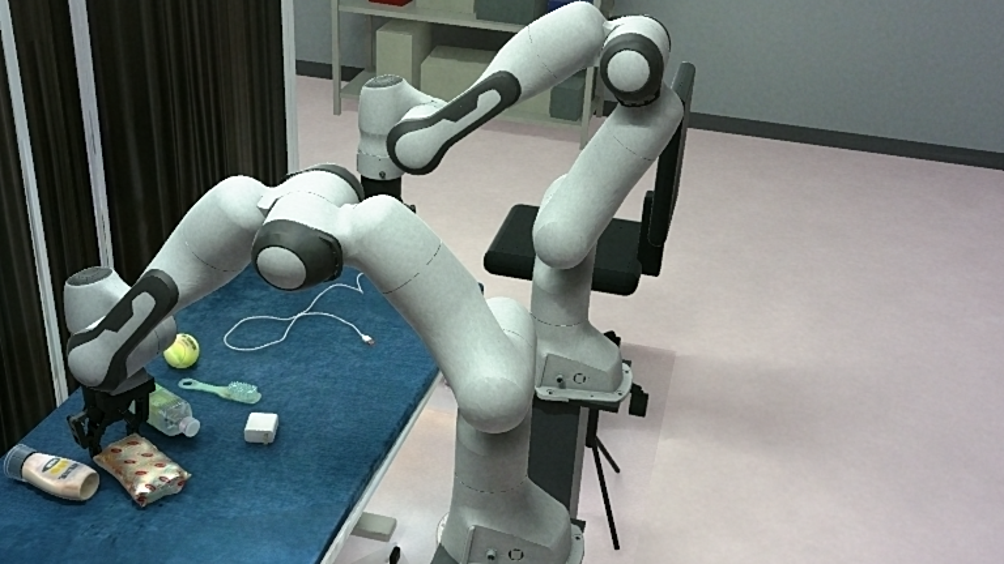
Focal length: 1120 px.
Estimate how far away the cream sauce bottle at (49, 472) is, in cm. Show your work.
Actual size ≈ 12.3 cm
Edges: (22, 464), (96, 488)
Size in the image = √((96 − 22)² + (488 − 464)²) = 78 px
Distance = focal length × actual size / size in the image = 1120 × 12.3 / 78 = 176.6 cm
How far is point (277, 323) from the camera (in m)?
2.300
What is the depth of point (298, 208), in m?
1.469
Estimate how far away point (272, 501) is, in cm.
181.5
